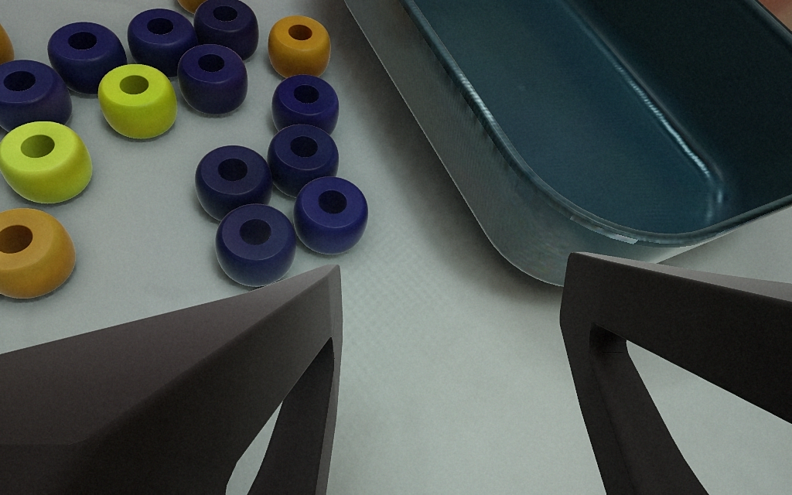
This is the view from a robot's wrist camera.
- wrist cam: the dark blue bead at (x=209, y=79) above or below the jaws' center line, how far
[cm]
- 1.4 cm up
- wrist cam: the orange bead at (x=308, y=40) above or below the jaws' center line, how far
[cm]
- 2.6 cm up
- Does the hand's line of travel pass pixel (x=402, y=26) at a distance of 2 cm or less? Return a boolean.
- false
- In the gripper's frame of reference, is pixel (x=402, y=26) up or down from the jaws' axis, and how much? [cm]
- 3.4 cm up
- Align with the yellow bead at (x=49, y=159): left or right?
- left
